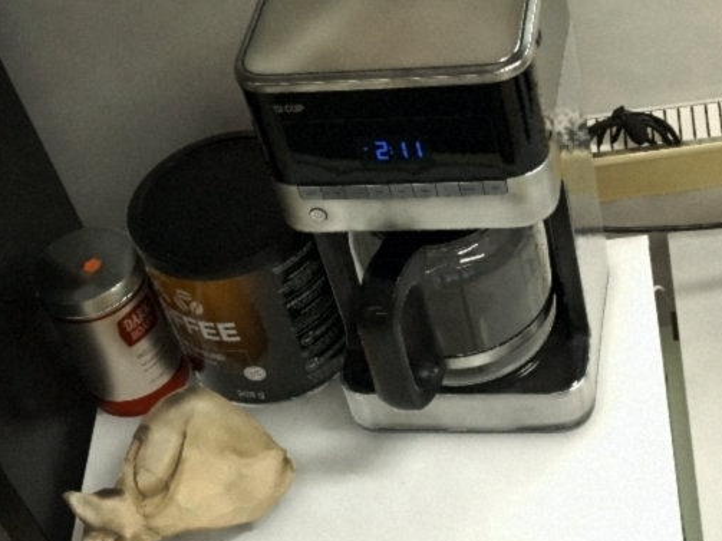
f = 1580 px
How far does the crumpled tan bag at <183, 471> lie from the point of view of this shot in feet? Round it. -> 4
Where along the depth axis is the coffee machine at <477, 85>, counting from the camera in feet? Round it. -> 3
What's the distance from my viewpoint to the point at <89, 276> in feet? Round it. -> 4
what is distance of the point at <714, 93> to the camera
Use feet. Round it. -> 5
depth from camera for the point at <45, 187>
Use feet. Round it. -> 5
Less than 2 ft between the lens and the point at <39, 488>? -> nope
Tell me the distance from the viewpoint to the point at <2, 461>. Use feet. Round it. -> 4
